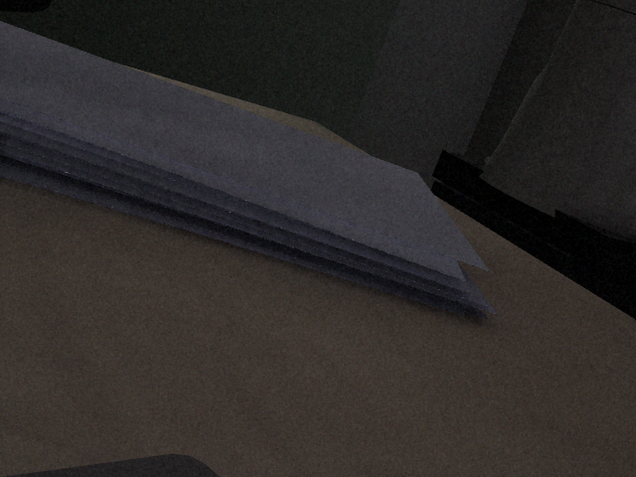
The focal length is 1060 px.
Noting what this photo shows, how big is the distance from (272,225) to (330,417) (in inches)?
5.78

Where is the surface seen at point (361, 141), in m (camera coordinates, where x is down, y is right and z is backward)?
(-0.186, 0.083, -2.030)

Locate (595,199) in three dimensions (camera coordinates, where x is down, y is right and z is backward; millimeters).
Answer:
(-26, 182, -696)

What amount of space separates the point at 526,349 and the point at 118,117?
200mm

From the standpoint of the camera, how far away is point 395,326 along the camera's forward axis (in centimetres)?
37.5

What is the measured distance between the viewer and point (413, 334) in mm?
374

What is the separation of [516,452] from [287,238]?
0.143m

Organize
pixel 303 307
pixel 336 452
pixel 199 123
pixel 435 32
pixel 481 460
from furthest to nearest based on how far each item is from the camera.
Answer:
pixel 435 32
pixel 199 123
pixel 303 307
pixel 481 460
pixel 336 452

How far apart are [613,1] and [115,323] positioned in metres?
0.513

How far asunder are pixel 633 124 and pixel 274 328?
17.25 inches

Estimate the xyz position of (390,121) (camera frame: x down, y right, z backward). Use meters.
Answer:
(-0.225, 0.139, -2.045)

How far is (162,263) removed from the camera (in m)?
0.345

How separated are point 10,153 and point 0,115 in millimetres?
31

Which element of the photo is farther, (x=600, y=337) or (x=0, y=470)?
(x=600, y=337)

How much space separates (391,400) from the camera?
11.89 inches

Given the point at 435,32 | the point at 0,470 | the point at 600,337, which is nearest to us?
the point at 0,470

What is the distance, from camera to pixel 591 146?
2.287 ft

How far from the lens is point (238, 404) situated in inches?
10.25

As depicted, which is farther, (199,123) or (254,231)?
(199,123)

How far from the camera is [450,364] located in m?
0.356

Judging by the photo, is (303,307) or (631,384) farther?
(631,384)

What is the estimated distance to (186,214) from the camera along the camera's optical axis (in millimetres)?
409

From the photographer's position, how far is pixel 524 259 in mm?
593
